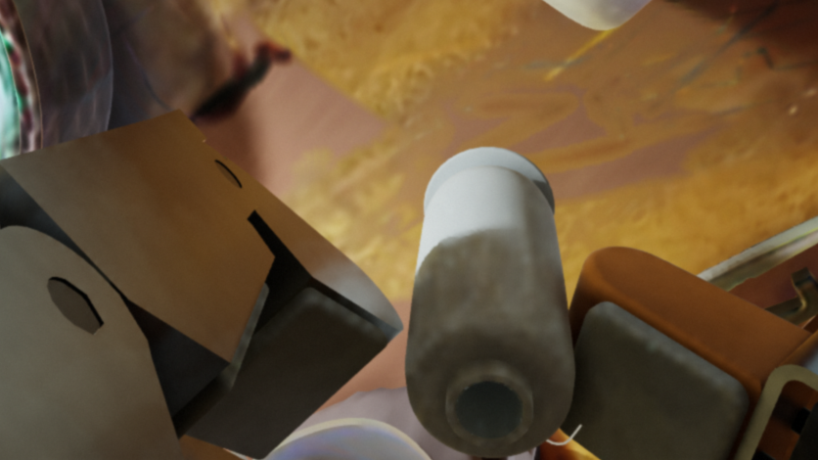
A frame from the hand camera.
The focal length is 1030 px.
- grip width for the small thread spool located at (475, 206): 2.4 cm
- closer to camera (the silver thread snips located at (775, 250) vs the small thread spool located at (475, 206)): The small thread spool
